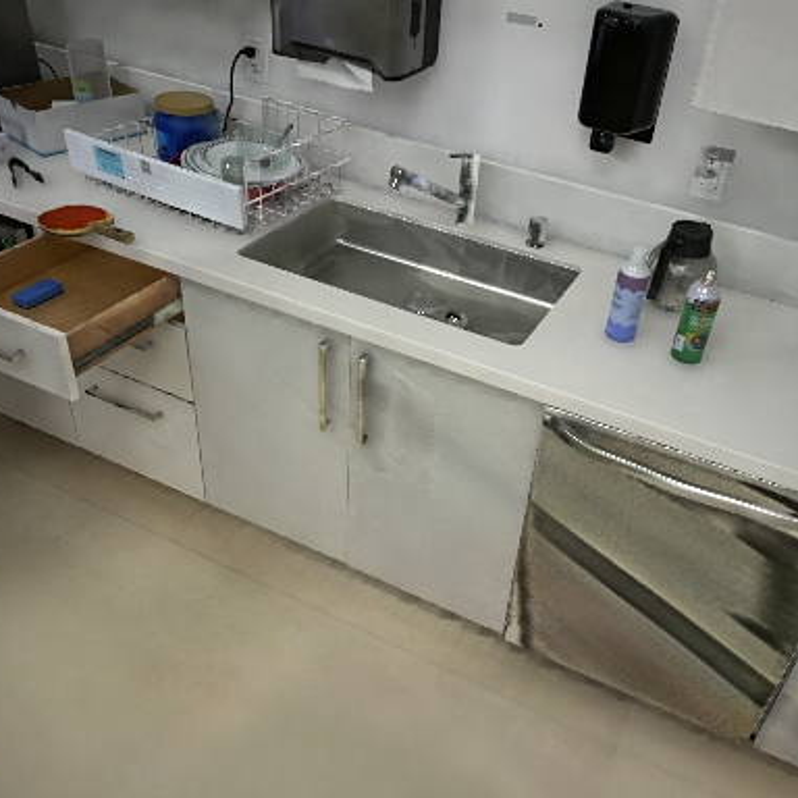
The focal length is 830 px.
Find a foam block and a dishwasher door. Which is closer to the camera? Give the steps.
Foam block: pixel (46, 289), depth ≈ 194.0 cm
Dishwasher door: pixel (653, 568), depth ≈ 170.7 cm
Comparison: 170.7 < 194.0
Closer to the camera: dishwasher door
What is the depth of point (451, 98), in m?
2.039
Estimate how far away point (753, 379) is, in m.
1.657
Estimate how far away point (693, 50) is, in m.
1.751
